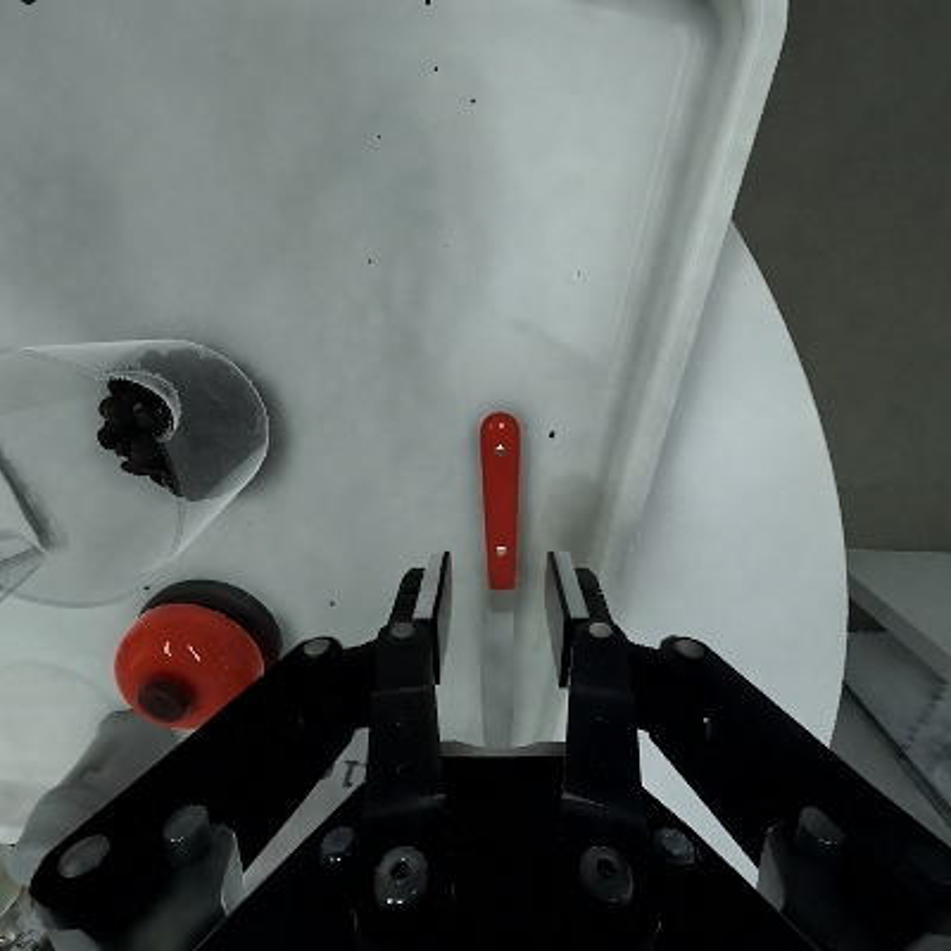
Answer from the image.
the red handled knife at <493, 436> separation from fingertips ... 2.9 in
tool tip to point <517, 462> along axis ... 2.8 in
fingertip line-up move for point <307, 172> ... left by 2.8 in and up by 5.0 in
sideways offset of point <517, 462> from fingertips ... right by 0.3 in
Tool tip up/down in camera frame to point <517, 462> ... up
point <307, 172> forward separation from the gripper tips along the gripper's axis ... 3.2 in
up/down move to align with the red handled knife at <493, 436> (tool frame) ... up by 1.1 in
